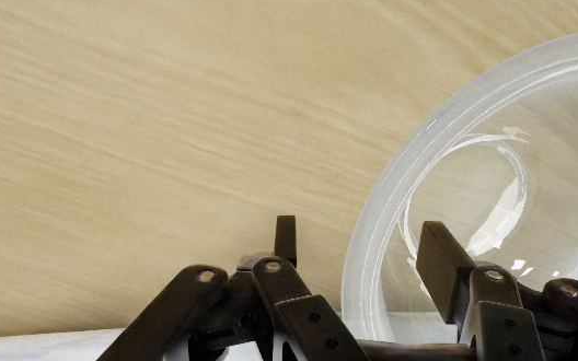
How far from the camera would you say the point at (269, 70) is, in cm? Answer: 19.7 centimeters
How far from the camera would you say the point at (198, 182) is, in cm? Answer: 20.9 centimeters
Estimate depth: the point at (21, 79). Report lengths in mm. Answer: 181 millimeters
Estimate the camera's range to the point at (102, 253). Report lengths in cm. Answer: 21.3 centimeters
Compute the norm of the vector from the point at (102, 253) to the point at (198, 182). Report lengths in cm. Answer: 6.1 centimeters
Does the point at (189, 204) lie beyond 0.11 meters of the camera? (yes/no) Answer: Yes
